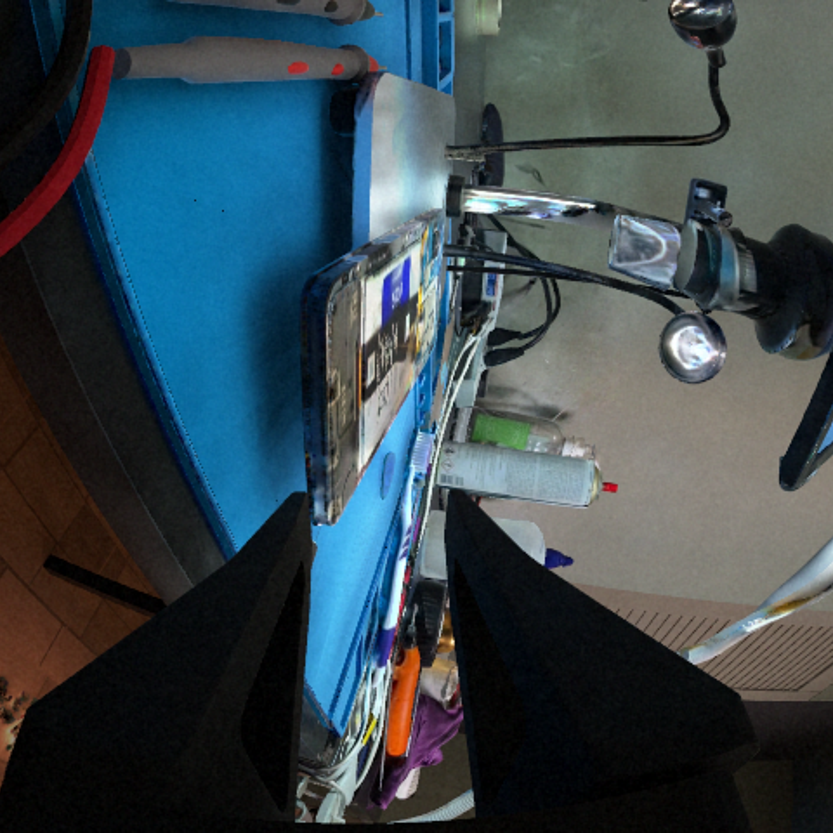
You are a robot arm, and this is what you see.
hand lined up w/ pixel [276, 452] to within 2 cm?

nope

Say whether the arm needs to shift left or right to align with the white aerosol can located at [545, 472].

right

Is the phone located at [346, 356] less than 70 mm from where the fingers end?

yep

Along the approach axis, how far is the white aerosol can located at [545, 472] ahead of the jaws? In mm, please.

323 mm

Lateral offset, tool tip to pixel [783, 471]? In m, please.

right by 0.200 m

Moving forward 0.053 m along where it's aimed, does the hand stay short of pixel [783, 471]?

yep

